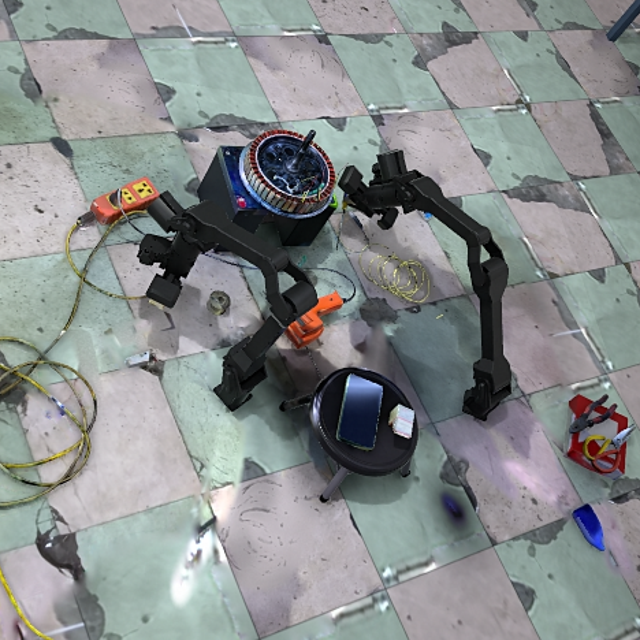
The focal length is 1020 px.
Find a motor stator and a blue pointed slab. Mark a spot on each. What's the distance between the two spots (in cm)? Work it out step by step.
Motor stator: pixel (286, 186), depth ≈ 226.4 cm
Blue pointed slab: pixel (580, 516), depth ≈ 237.3 cm
Difference in the image plane ≈ 101.8 cm
Depth difference = 237.3 − 226.4 = 10.9 cm
Distance = √(difference in the image plane² + depth difference²) = √(101.8² + 10.9²) = 102.4 cm
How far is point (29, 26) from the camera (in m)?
2.50
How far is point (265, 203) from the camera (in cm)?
224.5
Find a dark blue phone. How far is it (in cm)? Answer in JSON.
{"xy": [361, 415], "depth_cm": 212.0}
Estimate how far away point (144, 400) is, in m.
2.08
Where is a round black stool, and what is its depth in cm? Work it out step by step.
Pixel: (380, 464)
Edges: (331, 373), (376, 477)
Size in the image = √((376 − 331)² + (477 − 373)²) = 113 px
Physical size ≈ 23.9 cm
Depth = focal length × physical size ÷ size in the image = 1020 × 23.9 ÷ 113 = 215.7 cm
